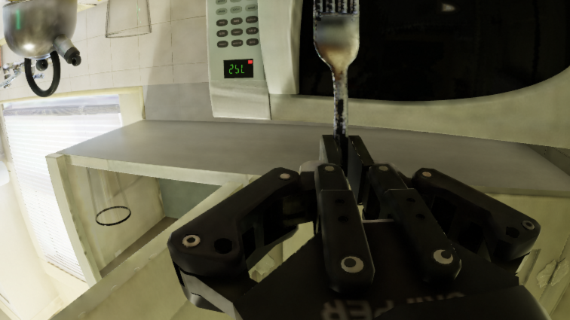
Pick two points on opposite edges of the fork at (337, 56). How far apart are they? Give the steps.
True size ≈ 2.1 cm
Edges: (318, 56), (356, 56)
Size in pixels = 356 - 318 = 38 px
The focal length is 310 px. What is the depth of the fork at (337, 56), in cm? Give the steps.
Distance from the camera = focal length × true size / size in pixels = 310 × 2.1 / 38 = 17.1 cm
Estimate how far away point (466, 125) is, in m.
0.26
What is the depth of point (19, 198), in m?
1.16
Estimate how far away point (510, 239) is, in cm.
7.8
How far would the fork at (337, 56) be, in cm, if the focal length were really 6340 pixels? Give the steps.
Distance from the camera = focal length × true size / size in pixels = 6340 × 2.1 / 38 = 350.4 cm
